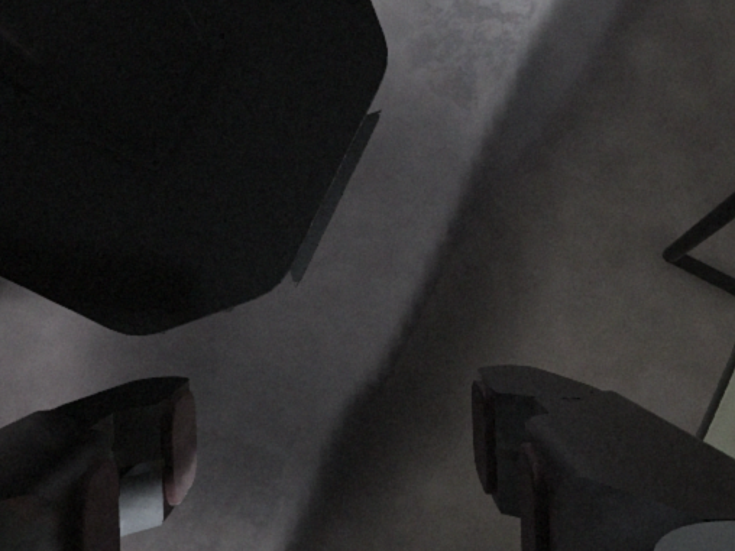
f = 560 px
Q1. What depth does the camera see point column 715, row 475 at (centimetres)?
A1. 8.5cm.

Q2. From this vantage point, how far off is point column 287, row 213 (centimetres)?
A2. 60.5cm.

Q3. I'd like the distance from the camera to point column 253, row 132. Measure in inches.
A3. 24.2in.

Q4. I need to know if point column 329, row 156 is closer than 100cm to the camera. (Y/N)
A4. Y.

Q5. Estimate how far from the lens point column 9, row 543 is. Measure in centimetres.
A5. 8.3cm.

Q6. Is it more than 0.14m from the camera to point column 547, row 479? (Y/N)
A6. N.

